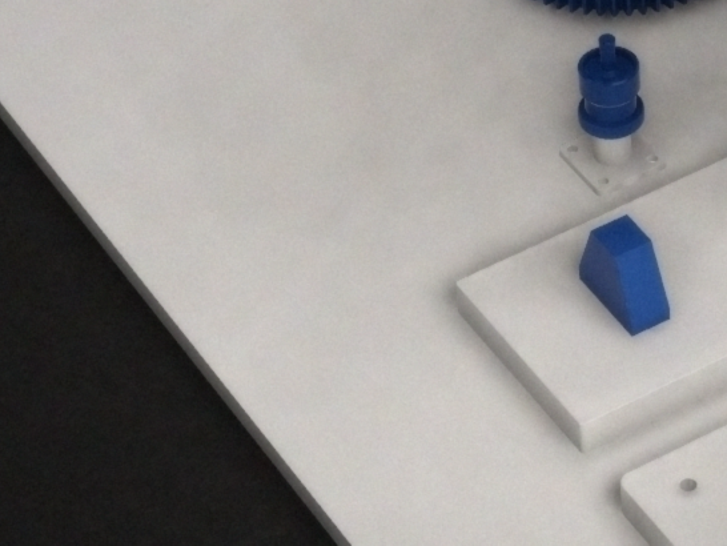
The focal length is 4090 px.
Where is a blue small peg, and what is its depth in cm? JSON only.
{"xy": [626, 282], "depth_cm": 81.9}
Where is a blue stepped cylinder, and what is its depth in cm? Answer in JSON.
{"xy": [607, 72], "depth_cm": 85.9}
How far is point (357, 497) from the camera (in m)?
0.806
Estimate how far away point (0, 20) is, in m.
0.924
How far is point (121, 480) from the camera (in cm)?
82.2
